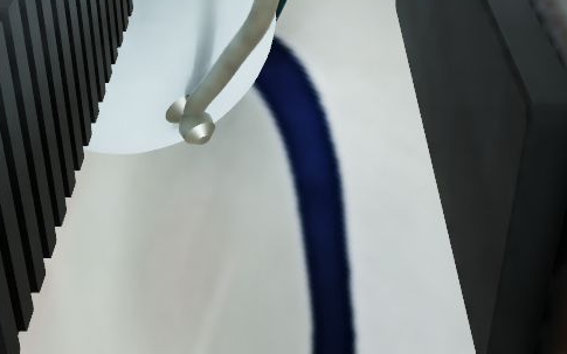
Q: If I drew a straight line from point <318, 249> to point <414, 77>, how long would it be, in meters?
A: 0.083
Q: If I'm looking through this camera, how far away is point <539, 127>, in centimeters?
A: 5.2
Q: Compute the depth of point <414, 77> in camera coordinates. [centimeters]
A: 9.7
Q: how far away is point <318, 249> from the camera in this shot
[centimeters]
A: 17.6
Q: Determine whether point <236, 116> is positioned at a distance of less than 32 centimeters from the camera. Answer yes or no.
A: Yes.
